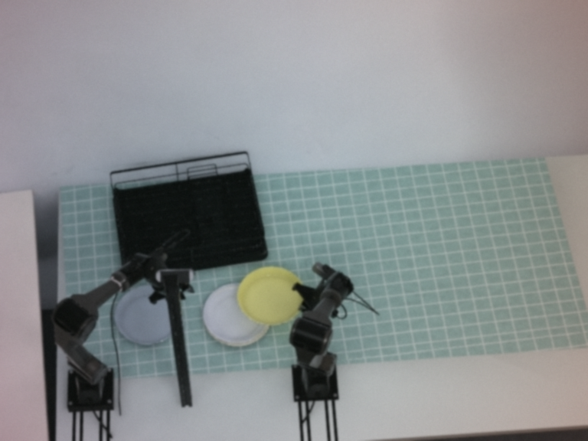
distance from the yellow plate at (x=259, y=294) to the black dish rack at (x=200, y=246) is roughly 0.21 m
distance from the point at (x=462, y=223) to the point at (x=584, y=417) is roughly 0.68 m
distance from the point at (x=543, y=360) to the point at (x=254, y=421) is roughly 0.82 m
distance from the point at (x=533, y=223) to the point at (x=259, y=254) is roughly 0.82 m
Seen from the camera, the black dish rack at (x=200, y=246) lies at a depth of 3.96 m.
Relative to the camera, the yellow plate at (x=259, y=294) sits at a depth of 3.95 m.
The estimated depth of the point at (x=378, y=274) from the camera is 4.07 m.
